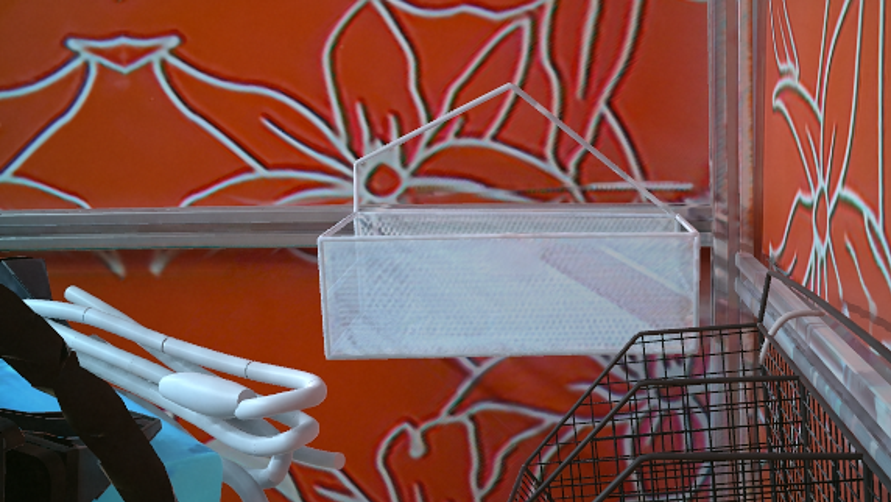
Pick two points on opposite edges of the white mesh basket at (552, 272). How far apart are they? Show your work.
True span ≈ 25.9 cm
Opposite edges: (336, 223), (681, 216)
Apparent span = √((681 − 336)² + (223 − 216)²) = 345 px
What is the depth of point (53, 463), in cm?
28.9
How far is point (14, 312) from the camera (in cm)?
19.6
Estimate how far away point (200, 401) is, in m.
0.397
